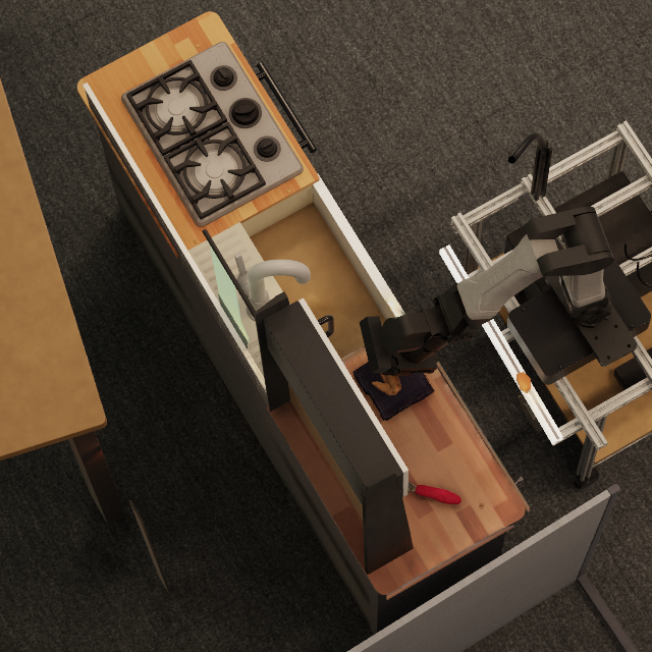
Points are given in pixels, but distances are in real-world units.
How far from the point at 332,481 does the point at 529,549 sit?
1.248 feet

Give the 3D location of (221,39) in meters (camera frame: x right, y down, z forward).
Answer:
(-0.187, -0.515, 4.682)

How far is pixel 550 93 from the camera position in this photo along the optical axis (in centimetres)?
520.3

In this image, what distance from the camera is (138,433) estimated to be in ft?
16.406

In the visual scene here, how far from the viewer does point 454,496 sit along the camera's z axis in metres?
4.394

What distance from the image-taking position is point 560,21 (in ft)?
17.229

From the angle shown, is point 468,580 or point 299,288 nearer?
point 468,580

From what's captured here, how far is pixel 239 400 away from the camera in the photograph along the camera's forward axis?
4.926 m

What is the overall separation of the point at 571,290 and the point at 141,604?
3.750 feet

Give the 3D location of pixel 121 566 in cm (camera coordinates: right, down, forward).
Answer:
(-38.5, 45.4, 491.9)

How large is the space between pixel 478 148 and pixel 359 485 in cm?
136.4

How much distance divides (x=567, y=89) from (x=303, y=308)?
1.381m

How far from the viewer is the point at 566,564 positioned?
4.644m

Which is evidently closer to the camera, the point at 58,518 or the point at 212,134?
the point at 212,134

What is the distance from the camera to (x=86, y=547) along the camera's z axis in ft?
16.183

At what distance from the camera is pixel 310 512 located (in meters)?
4.795
